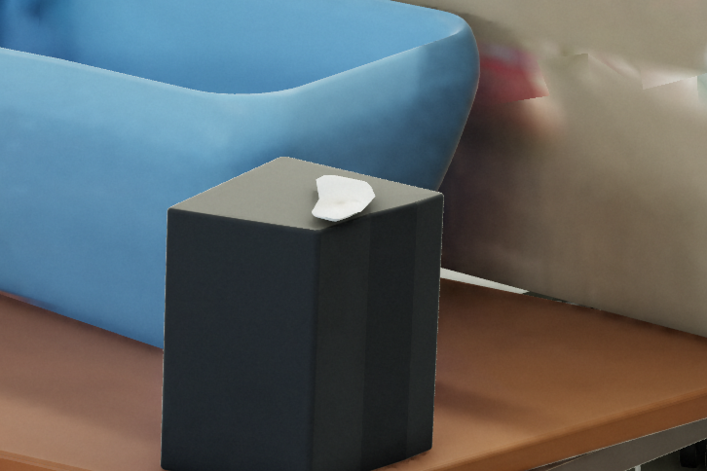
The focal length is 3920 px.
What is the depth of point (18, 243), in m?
2.269
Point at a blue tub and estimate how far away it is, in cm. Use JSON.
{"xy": [93, 80], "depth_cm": 217.1}
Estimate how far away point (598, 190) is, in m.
2.279
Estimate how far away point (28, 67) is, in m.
2.209
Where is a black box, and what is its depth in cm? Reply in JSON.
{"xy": [252, 275], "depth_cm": 196.9}
